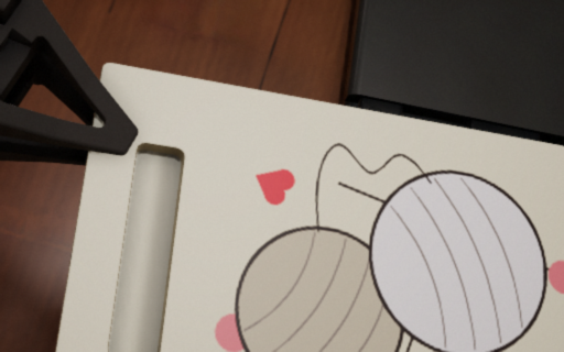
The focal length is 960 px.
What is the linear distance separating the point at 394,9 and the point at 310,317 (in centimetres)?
38.9

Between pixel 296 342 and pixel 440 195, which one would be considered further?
pixel 440 195

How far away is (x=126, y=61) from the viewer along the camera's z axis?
764mm

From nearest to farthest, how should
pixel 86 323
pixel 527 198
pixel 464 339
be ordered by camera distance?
pixel 86 323
pixel 464 339
pixel 527 198

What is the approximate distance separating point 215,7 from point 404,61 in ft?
0.542

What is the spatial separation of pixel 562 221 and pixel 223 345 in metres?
0.188

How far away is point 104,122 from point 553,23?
46.9 centimetres

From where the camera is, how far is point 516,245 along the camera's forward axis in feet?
1.567

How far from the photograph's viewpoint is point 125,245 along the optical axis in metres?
0.438

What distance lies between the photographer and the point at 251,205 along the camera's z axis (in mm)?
450

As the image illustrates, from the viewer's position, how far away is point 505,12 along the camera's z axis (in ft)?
2.564

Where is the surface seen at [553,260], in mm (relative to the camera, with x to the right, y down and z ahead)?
(136, 42, 480)

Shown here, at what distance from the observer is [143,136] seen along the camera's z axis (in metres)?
0.447

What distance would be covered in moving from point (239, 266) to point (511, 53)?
41.3 cm

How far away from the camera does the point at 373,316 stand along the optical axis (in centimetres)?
44.7

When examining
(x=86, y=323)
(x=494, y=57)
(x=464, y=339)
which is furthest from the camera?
(x=494, y=57)

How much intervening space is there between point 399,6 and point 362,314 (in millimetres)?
382

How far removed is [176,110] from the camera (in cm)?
45.6

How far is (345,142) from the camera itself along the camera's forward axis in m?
0.472

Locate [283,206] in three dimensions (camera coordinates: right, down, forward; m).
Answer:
(0.001, 0.014, 0.454)

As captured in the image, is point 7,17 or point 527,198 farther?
point 527,198

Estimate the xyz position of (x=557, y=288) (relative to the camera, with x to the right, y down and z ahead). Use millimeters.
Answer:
(137, 56, 476)

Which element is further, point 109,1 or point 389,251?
point 109,1
